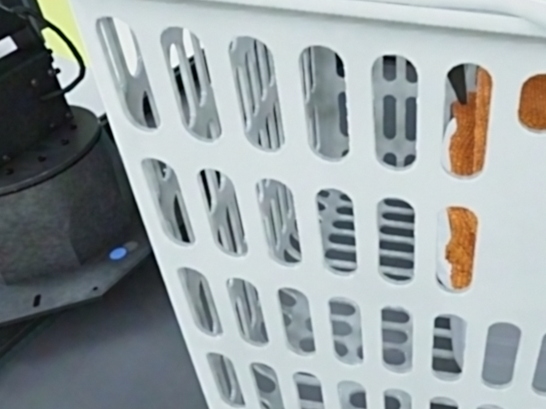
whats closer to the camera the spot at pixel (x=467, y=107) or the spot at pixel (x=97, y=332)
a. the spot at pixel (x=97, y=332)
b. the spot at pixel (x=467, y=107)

b. the spot at pixel (x=467, y=107)

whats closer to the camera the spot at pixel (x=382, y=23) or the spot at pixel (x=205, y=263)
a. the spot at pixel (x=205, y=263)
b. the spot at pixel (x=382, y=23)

b. the spot at pixel (x=382, y=23)

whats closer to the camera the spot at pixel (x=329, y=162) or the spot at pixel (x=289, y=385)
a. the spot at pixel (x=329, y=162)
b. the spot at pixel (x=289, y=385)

a. the spot at pixel (x=329, y=162)

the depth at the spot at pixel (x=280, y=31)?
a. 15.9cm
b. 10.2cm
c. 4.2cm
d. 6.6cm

a. 15.9cm

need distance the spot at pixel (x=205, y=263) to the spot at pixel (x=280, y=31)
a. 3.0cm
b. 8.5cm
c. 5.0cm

b. 8.5cm

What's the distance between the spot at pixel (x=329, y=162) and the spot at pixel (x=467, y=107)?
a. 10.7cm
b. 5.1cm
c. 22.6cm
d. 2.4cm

c. 22.6cm

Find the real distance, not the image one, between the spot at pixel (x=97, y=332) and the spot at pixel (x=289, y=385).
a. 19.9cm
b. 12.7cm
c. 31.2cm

c. 31.2cm

